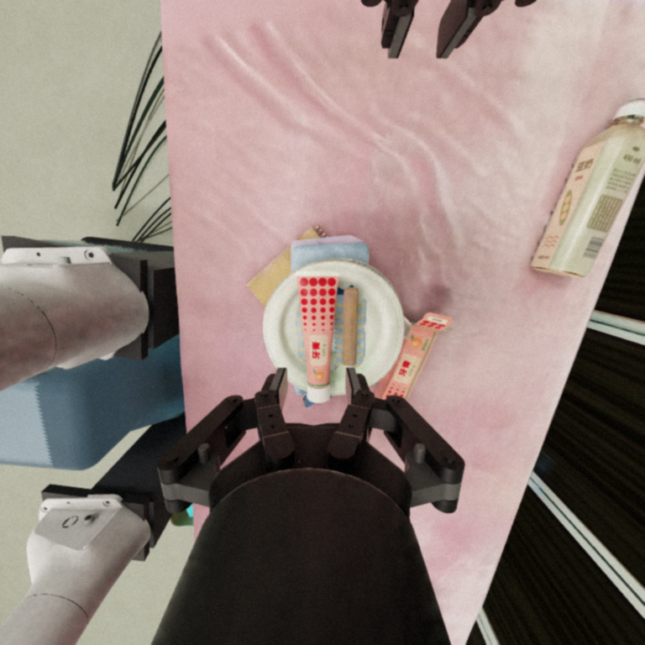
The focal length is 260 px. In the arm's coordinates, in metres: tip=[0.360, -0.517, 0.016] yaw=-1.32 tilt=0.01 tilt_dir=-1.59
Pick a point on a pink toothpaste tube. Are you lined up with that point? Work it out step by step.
Pink toothpaste tube: at (309, 284)
Where the gripper would land: (317, 335)
Offset right in the picture ≈ -0.009 m
Offset up in the picture ≈ 0.060 m
Picture right, in the arm's axes = (cos(yaw), sin(yaw)) = (cos(-1.32), sin(-1.32)) = (0.248, -0.969)
Picture up, in the arm's axes = (-sin(yaw), cos(yaw)) = (0.969, 0.248)
Move = offset right * picture right + offset up * picture up = -0.009 * (0.248, -0.969) + 0.060 * (0.969, 0.248) = (0.056, 0.024) m
Goal = tip + move = (0.360, -0.517) + (0.056, 0.024) = (0.416, -0.493) m
Length of the move = sqrt(0.056^2 + 0.024^2) = 0.061 m
Lined up (within 0.02 m)? 0.061 >= 0.02, so no
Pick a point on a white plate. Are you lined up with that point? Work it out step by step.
White plate: at (380, 359)
Where the gripper would land: (317, 335)
Offset right in the picture ≈ 0.082 m
Offset up in the picture ≈ -0.041 m
Picture right, in the arm's axes = (cos(yaw), sin(yaw)) = (cos(-1.32), sin(-1.32)) = (0.248, -0.969)
Picture up, in the arm's axes = (-sin(yaw), cos(yaw)) = (0.969, 0.248)
Move = offset right * picture right + offset up * picture up = 0.082 * (0.248, -0.969) + (-0.041) * (0.969, 0.248) = (-0.019, -0.090) m
Goal = tip + move = (0.360, -0.517) + (-0.019, -0.090) = (0.341, -0.607) m
Length of the move = sqrt((-0.019)^2 + (-0.090)^2) = 0.092 m
Lined up (within 0.02 m)? 0.092 >= 0.02, so no
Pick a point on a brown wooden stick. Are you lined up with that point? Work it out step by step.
Brown wooden stick: at (348, 292)
Where the gripper would land: (317, 335)
Offset right in the picture ≈ 0.036 m
Offset up in the picture ≈ 0.050 m
Picture right, in the arm's axes = (cos(yaw), sin(yaw)) = (cos(-1.32), sin(-1.32)) = (0.248, -0.969)
Picture up, in the arm's axes = (-sin(yaw), cos(yaw)) = (0.969, 0.248)
Move = offset right * picture right + offset up * picture up = 0.036 * (0.248, -0.969) + 0.050 * (0.969, 0.248) = (0.057, -0.022) m
Goal = tip + move = (0.360, -0.517) + (0.057, -0.022) = (0.417, -0.539) m
Length of the move = sqrt(0.057^2 + (-0.022)^2) = 0.061 m
Lined up (within 0.02 m)? 0.061 >= 0.02, so no
